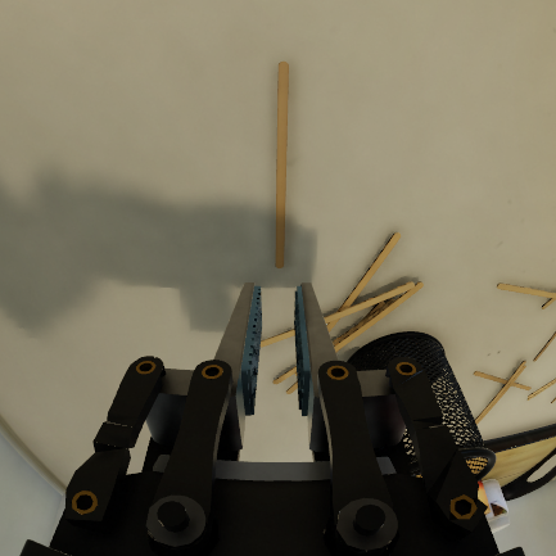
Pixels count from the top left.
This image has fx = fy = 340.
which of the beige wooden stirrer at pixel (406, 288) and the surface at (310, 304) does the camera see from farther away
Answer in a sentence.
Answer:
Of the beige wooden stirrer at pixel (406, 288) and the surface at (310, 304), the one farther from the camera is the beige wooden stirrer at pixel (406, 288).
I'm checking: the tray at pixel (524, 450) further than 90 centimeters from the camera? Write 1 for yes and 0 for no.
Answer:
0
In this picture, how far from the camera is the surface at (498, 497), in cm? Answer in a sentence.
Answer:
The surface at (498, 497) is at a depth of 39.7 centimeters.
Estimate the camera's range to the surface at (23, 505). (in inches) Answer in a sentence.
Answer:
The surface at (23, 505) lies at roughly 14.3 inches from the camera.
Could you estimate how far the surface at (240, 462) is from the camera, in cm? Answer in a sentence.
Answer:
The camera sees the surface at (240, 462) at a depth of 6.8 centimeters.
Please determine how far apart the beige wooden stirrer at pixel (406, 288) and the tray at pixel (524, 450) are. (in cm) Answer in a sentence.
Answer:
distance from the beige wooden stirrer at pixel (406, 288) to the tray at pixel (524, 450) is roughly 44.7 centimeters
